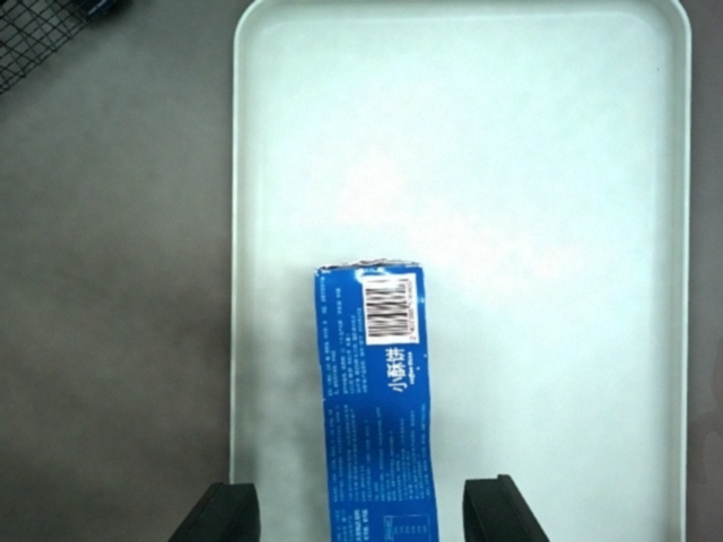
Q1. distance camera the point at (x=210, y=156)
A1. 11.4 inches

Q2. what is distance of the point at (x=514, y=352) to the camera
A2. 10.9 inches

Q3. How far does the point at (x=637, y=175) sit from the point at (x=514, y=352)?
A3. 5.1 inches

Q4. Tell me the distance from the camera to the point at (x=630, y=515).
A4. 10.8 inches

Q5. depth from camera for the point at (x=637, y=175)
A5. 10.7 inches

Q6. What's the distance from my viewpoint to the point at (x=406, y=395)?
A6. 8.8 inches

